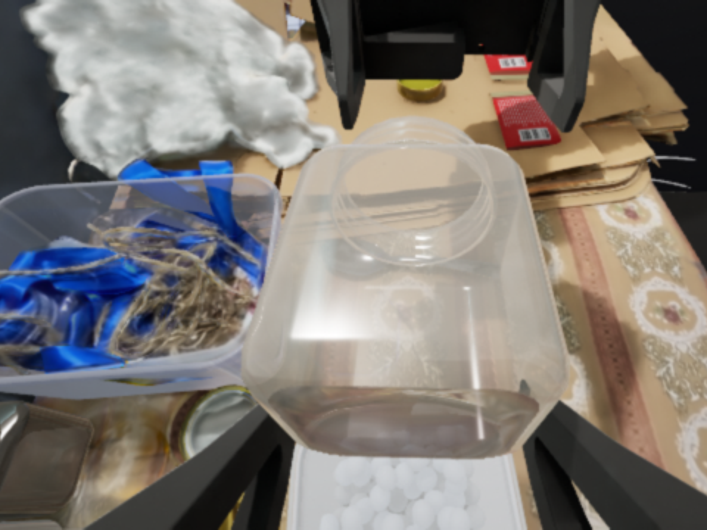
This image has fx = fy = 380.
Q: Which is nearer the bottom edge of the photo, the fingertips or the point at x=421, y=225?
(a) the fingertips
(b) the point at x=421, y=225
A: (a)
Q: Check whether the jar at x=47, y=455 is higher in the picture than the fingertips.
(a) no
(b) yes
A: (a)
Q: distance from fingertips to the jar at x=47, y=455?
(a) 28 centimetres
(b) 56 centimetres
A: (a)
